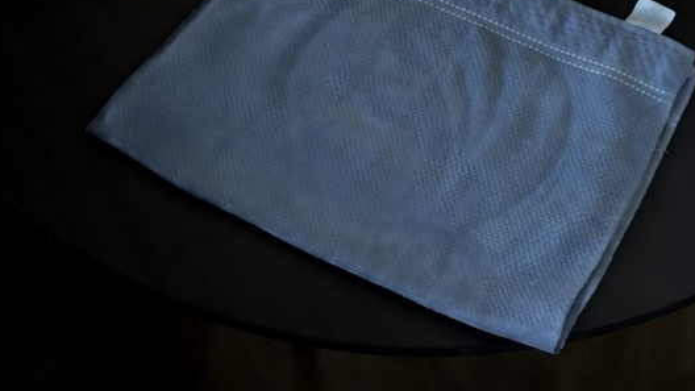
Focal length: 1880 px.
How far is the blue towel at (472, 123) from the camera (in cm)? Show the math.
True span ≈ 43.5 cm
Edge pixels: (205, 0), (640, 200)
Span in pixels = √((640 − 205)² + (200 − 0)²) = 479 px
Depth = focal length × true span / span in pixels = 1880 × 43.5 / 479 = 170.7 cm
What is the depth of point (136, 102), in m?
1.644
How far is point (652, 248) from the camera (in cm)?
161.0
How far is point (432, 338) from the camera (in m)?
1.550
